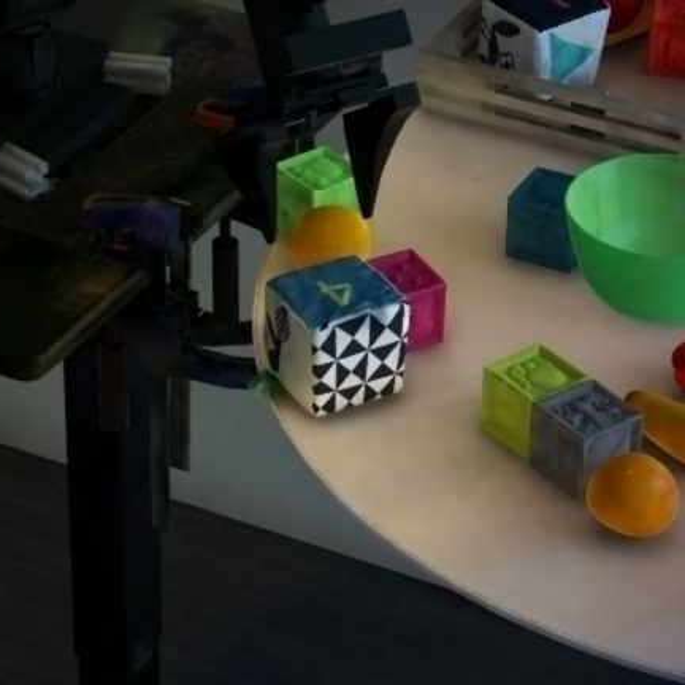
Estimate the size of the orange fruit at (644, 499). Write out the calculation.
Actual span ≈ 6.1 cm
Edge pixels: (594, 474), (675, 514)
Span in pixels = √((675 - 594)² + (514 - 474)²) = 90 px
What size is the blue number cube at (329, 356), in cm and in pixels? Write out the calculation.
Actual span ≈ 12.2 cm
Edge pixels: (319, 416), (347, 256)
Span in pixels = √((347 - 319)² + (416 - 256)²) = 162 px
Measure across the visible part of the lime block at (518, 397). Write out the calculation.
Actual span ≈ 7.5 cm
Edge pixels: (490, 435), (553, 352)
Span in pixels = √((553 - 490)² + (435 - 352)²) = 104 px
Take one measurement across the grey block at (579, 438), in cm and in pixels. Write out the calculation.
Actual span ≈ 7.6 cm
Edge pixels: (548, 480), (613, 393)
Span in pixels = √((613 - 548)² + (480 - 393)²) = 109 px
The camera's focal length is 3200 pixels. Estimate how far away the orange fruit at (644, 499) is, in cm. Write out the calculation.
Distance from the camera = focal length · actual span / span in pixels = 3200 · 6.1 / 90 = 216.9 cm
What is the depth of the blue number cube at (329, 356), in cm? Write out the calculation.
Distance from the camera = focal length · actual span / span in pixels = 3200 · 12.2 / 162 = 241.0 cm
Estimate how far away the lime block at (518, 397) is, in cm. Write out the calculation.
Distance from the camera = focal length · actual span / span in pixels = 3200 · 7.5 / 104 = 230.8 cm
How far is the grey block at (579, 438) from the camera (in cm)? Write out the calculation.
Distance from the camera = focal length · actual span / span in pixels = 3200 · 7.6 / 109 = 223.1 cm
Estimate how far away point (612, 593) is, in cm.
214.1
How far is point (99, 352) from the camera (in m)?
2.689
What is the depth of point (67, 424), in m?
2.841
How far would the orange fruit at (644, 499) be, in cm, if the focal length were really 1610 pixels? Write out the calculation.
Distance from the camera = focal length · actual span / span in pixels = 1610 · 6.1 / 90 = 109.1 cm
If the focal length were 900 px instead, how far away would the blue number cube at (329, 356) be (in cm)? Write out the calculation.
Distance from the camera = focal length · actual span / span in pixels = 900 · 12.2 / 162 = 67.8 cm
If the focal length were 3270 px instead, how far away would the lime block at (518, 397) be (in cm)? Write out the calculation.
Distance from the camera = focal length · actual span / span in pixels = 3270 · 7.5 / 104 = 235.8 cm
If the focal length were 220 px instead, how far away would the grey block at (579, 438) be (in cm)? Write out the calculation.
Distance from the camera = focal length · actual span / span in pixels = 220 · 7.6 / 109 = 15.3 cm
